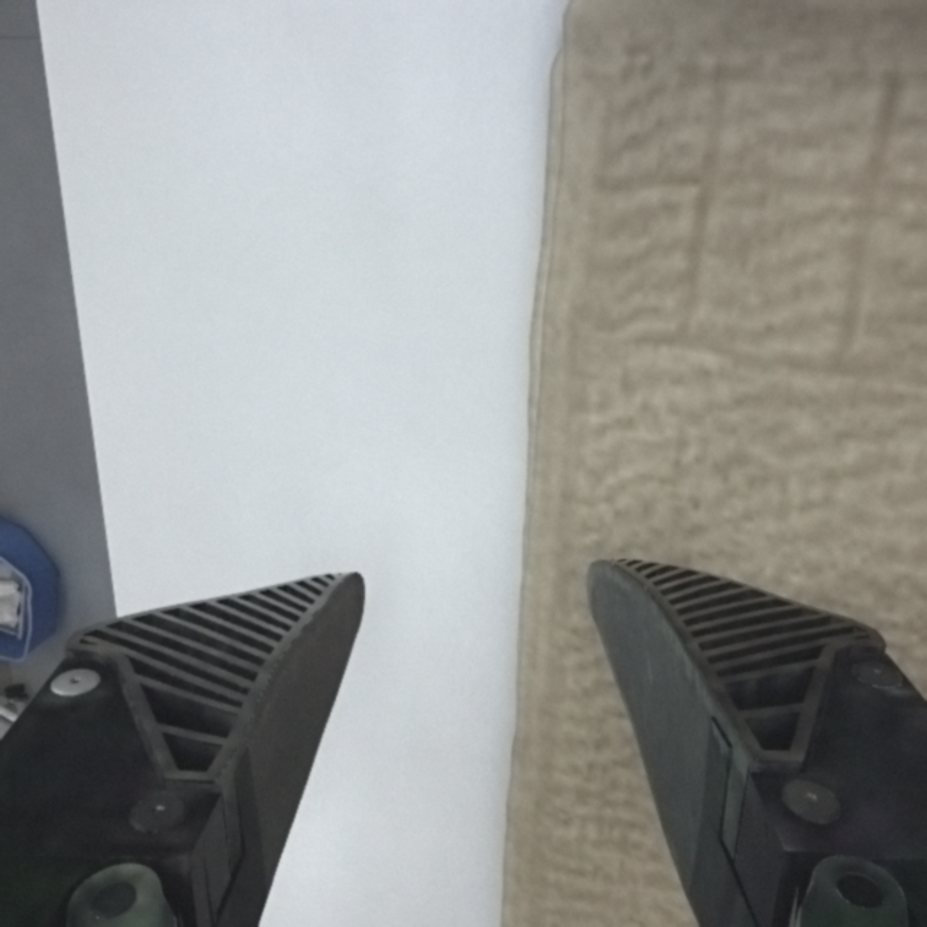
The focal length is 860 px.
Q1. From the wrist cam's point of view, where is pixel (228, 303) relative to the gripper's aim, horizontally and vertically? Measure in inches. Answer in a sentence.
A1. The offset is 2.6 inches to the left and 1.2 inches up.

Q2. can u tell if pixel (791, 371) is left or right of gripper
Tell me briefly.
A2. Right, I think.

Q3. Along the line the hand is pointing, how far ahead of the fingertips does pixel (791, 371) lie? Measure in inches. Tell me briefly.
A3. Around 0.8 inches forward.

